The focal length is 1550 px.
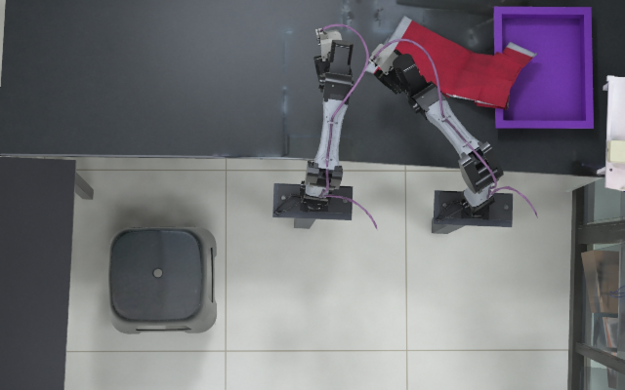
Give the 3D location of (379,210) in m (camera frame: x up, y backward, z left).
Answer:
(-0.051, -5.187, -0.223)

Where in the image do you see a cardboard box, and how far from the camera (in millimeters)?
(595, 265), 4877 millimeters

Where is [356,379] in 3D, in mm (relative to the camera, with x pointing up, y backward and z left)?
(-612, -5133, -147)

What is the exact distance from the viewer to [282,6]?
4484 mm

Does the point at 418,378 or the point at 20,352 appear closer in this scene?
the point at 20,352

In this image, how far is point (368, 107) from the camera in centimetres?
447.1

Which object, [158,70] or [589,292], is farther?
[589,292]

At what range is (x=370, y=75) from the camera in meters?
4.480

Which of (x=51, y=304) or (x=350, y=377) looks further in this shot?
(x=350, y=377)

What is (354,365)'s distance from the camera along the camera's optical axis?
5137 millimetres

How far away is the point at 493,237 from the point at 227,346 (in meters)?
0.961

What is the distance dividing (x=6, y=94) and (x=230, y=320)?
3.822 feet

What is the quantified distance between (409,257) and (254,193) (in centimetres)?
56.0

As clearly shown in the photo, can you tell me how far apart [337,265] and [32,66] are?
1293mm

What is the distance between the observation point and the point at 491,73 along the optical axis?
4.427 m

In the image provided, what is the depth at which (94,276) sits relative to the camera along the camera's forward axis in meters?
5.119

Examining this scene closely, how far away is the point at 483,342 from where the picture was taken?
516.6 cm

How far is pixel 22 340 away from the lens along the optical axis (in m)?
4.363
